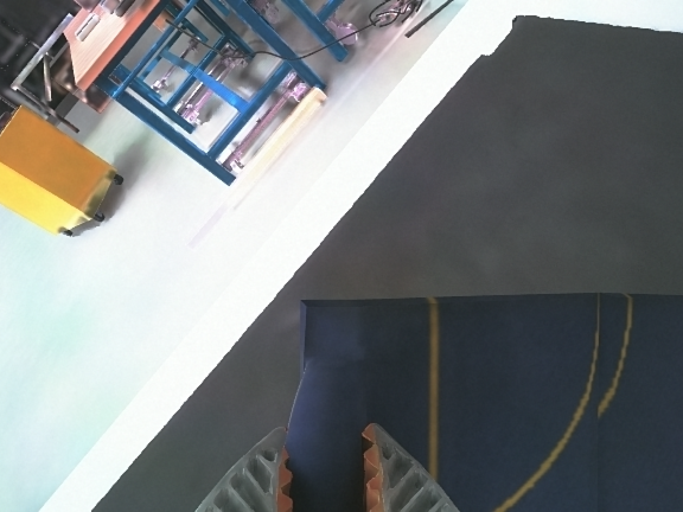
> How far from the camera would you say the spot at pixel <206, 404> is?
Approximately 0.825 m.
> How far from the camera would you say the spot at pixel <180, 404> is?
Approximately 0.896 m.
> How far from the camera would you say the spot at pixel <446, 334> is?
Approximately 0.127 m.
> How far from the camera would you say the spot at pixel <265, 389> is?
Approximately 0.754 m.
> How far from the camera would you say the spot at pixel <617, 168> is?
Approximately 0.564 m.
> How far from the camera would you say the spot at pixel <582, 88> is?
Approximately 0.656 m.
